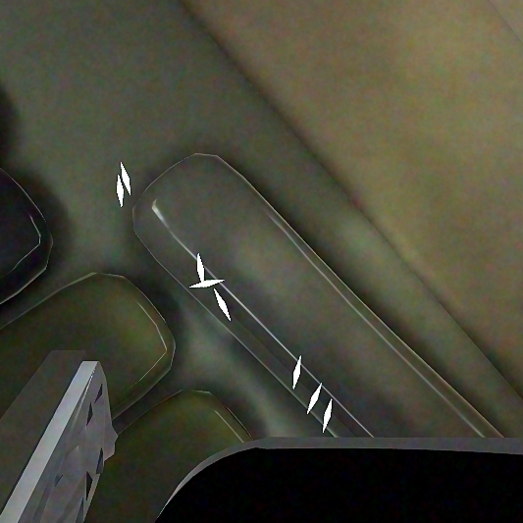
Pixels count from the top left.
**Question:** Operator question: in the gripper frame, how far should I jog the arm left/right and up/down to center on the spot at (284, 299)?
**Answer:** 2.5 cm left / 8.4 cm down

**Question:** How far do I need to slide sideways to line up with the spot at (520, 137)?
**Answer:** 6.3 cm right

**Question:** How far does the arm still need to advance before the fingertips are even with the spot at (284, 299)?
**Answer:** 18.3 cm

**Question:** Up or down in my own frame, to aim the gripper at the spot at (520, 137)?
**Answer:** down

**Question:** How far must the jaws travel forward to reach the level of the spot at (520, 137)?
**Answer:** 18.6 cm

